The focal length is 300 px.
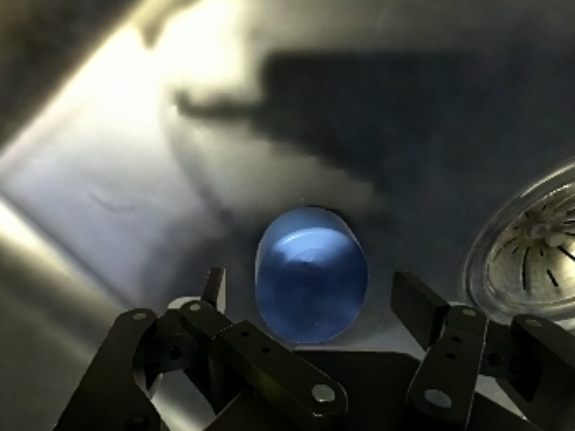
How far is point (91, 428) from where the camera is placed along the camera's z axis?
0.187ft

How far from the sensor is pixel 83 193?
0.471ft

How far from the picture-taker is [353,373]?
0.084 m

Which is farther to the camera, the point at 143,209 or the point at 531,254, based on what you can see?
the point at 531,254

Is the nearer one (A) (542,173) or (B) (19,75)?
(B) (19,75)

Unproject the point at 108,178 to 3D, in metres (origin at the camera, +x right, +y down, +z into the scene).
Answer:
(-0.090, -0.018, 0.142)

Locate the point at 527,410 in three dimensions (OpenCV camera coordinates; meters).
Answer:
(0.076, 0.064, 0.105)

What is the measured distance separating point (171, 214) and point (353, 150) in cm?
9.7

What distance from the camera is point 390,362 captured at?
3.55 inches

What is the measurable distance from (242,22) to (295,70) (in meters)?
0.027

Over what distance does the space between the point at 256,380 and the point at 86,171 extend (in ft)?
0.421

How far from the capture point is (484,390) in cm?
24.7

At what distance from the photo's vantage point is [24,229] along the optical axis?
147mm

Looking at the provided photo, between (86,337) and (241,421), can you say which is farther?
(86,337)

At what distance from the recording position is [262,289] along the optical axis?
0.144 metres

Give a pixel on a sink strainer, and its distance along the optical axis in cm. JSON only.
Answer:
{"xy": [570, 219], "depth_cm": 21.5}

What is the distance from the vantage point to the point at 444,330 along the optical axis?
97 mm

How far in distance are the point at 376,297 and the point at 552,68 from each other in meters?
0.134
